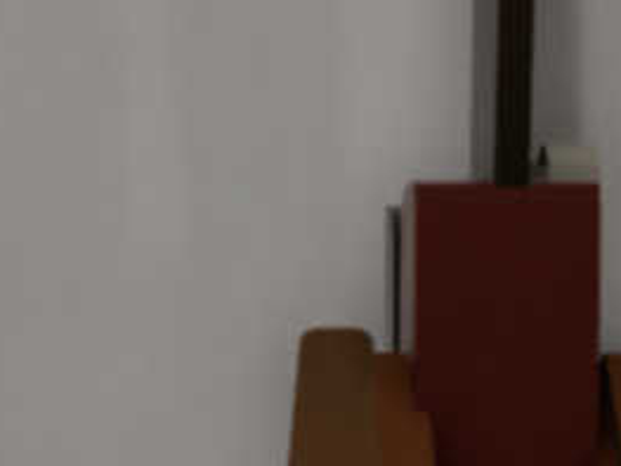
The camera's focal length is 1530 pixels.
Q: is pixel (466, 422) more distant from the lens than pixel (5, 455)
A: no
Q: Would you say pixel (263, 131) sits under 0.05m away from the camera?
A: no
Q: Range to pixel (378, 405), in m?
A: 0.087m
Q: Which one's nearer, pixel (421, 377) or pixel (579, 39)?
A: pixel (421, 377)
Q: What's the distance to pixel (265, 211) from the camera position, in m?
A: 0.120m
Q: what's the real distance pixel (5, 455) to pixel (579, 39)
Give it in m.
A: 0.056m
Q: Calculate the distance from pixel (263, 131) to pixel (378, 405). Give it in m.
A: 0.038m
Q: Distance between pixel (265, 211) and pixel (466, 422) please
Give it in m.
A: 0.038m
